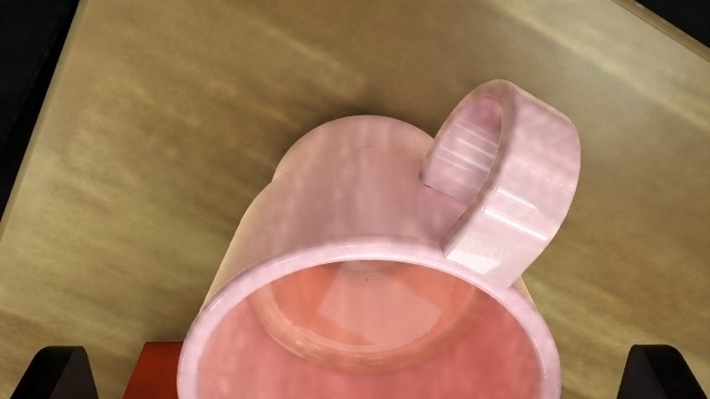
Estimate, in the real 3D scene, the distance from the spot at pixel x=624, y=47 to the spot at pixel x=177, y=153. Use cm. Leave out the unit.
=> 10.4
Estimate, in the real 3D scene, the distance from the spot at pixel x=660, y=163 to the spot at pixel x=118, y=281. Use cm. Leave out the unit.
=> 14.0
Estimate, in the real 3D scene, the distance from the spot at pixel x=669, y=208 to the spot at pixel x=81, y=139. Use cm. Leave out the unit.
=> 14.3
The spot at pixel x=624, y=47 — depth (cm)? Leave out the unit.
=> 14.8
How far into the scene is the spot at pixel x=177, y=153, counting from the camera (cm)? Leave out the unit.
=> 16.1
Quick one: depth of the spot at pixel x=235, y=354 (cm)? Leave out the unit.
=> 13.1
